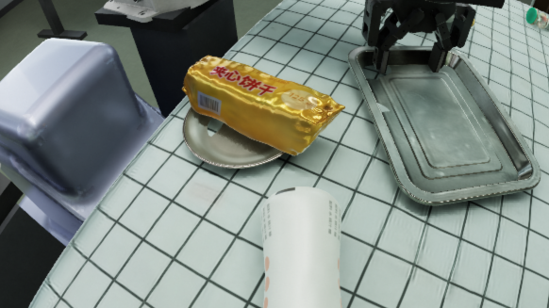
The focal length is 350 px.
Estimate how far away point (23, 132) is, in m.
0.356
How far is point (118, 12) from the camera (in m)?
0.499
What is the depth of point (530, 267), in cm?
27.0
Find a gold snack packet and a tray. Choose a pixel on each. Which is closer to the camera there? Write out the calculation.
Gold snack packet: pixel (261, 94), depth ≈ 30.7 cm
Tray: pixel (455, 113), depth ≈ 37.3 cm
Compare the depths: 30.7 < 37.3
Answer: gold snack packet
